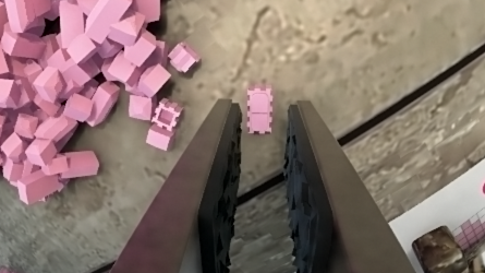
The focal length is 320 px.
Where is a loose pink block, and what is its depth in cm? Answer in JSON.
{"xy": [257, 115], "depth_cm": 10.2}
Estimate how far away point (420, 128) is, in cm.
10.9
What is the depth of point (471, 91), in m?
0.10
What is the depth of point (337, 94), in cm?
10.6
